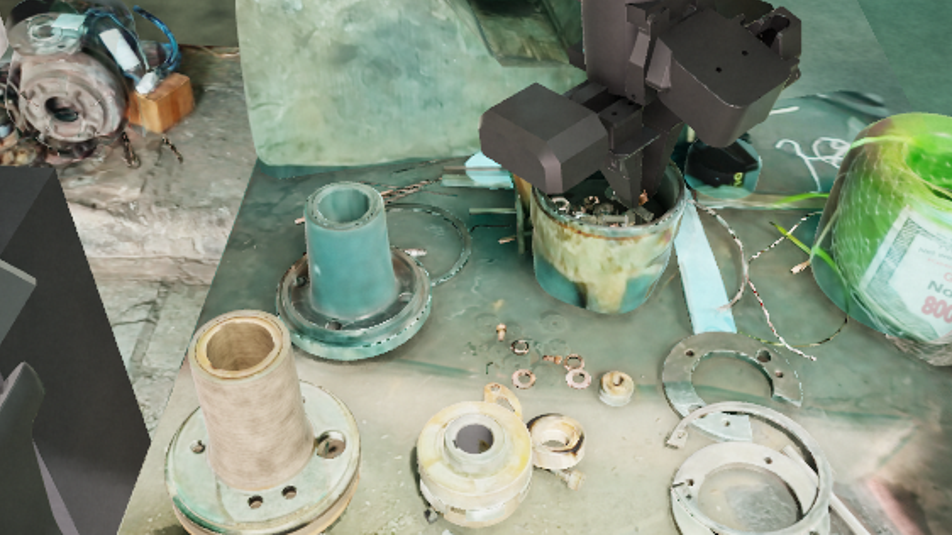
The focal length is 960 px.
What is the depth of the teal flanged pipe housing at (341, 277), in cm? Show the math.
Physical span ≈ 9.3 cm
Edge pixels: (304, 216), (387, 351)
Apparent span = √((387 - 304)² + (351 - 216)²) = 158 px
Depth = focal length · physical span / apparent span = 960 · 9.3 / 158 = 56.5 cm
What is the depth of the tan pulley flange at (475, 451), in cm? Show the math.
Physical span ≈ 6.4 cm
Edge pixels: (475, 401), (475, 527)
Apparent span = 527 - 401 = 126 px
Depth = focal length · physical span / apparent span = 960 · 6.4 / 126 = 48.8 cm
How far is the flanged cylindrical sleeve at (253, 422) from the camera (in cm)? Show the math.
Physical span ≈ 8.4 cm
Edge pixels: (182, 422), (355, 422)
Apparent span = 355 - 182 = 173 px
Depth = focal length · physical span / apparent span = 960 · 8.4 / 173 = 46.6 cm
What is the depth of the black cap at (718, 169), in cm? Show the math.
Physical span ≈ 5.4 cm
Edge pixels: (684, 169), (760, 169)
Apparent span = 760 - 684 = 76 px
Depth = focal length · physical span / apparent span = 960 · 5.4 / 76 = 68.2 cm
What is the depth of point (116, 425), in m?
0.825
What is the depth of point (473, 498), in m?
0.466
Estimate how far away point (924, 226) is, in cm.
54.0
